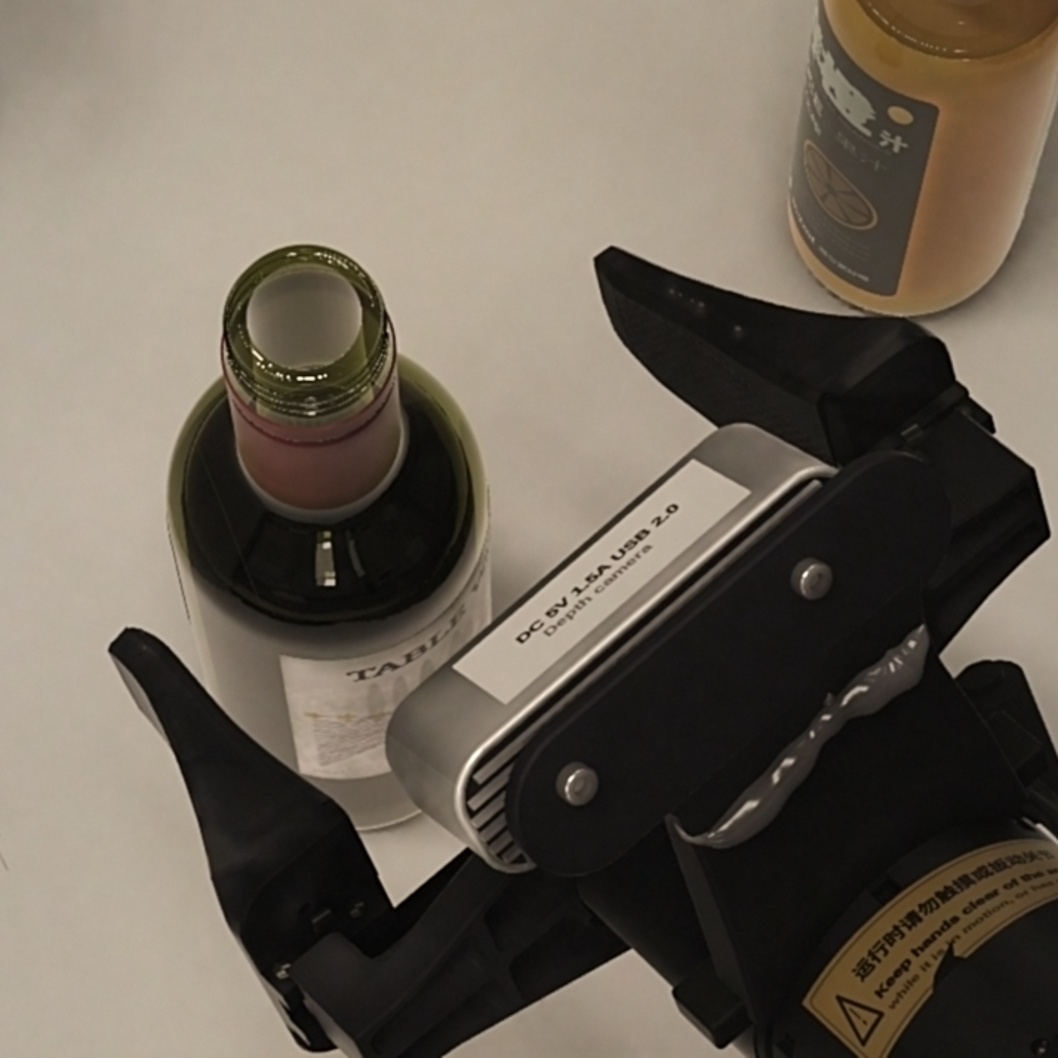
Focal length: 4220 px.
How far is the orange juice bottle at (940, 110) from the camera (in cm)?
88.5
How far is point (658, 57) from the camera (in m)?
0.982
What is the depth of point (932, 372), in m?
0.691
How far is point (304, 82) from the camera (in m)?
0.982
